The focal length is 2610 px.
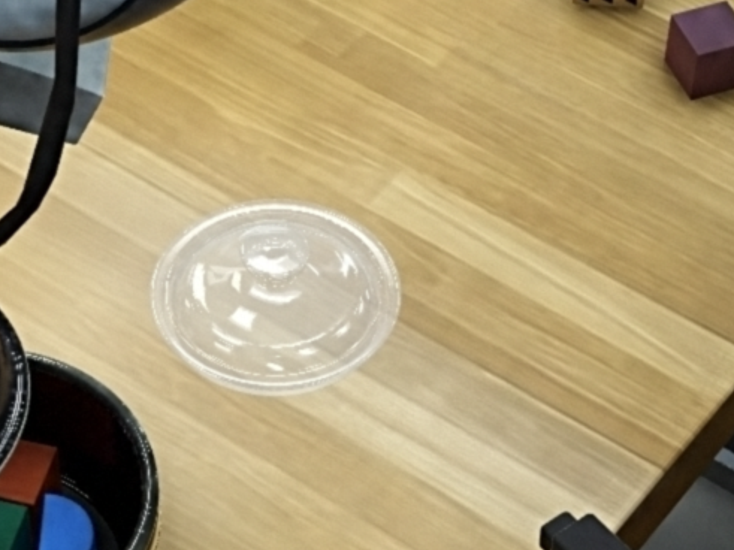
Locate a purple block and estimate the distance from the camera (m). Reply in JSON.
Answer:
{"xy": [697, 59], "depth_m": 1.039}

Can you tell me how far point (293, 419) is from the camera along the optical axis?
94.5 centimetres

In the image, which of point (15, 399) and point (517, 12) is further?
point (517, 12)

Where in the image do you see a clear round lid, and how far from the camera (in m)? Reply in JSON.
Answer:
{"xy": [311, 284], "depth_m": 0.960}

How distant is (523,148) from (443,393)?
0.426 feet

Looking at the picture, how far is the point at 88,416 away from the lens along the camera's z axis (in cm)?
88.9

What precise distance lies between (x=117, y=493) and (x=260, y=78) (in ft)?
0.742

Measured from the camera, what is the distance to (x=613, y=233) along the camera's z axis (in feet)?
3.308

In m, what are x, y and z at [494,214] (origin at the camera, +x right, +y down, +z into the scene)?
(0.049, -0.023, 1.013)

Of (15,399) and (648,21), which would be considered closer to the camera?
(15,399)

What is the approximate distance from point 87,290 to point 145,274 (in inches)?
0.91

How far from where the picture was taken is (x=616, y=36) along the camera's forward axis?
3.547 ft

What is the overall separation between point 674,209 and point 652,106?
57 millimetres

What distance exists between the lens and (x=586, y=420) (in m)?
0.947

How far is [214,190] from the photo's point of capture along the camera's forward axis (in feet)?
3.341

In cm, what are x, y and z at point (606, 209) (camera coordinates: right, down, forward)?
(9.3, -2.5, 101.6)

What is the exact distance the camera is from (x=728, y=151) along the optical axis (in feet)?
3.408

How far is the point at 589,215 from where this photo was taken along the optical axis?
101.4 cm
